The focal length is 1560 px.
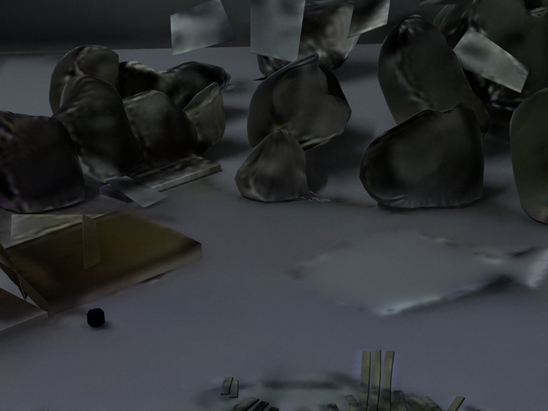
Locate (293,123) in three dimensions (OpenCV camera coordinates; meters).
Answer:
(0.015, -0.061, 1.174)

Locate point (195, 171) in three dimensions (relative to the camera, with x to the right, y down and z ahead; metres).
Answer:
(-0.061, -0.026, 1.213)

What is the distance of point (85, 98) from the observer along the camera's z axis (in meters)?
1.192

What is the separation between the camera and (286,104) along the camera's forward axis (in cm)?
116.3

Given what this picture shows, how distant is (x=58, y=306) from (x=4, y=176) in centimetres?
19.5

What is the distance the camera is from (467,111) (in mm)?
1134

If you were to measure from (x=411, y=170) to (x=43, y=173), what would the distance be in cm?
27.1

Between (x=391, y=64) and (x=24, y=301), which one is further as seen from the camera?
(x=391, y=64)

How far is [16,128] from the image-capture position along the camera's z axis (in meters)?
1.153

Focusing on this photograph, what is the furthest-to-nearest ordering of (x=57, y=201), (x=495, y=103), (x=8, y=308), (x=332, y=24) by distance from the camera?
(x=332, y=24) > (x=495, y=103) > (x=57, y=201) > (x=8, y=308)

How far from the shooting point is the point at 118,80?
1.290 m

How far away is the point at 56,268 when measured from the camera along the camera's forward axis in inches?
40.78

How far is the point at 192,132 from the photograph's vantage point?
122.4 centimetres

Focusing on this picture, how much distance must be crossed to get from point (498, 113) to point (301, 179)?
204 millimetres

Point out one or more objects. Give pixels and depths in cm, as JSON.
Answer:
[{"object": "flat yellow-brown block", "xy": [67, 251], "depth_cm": 106.2}]

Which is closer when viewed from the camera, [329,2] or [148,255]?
[148,255]

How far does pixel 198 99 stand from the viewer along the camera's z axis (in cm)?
126.3

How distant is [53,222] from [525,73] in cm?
37.4
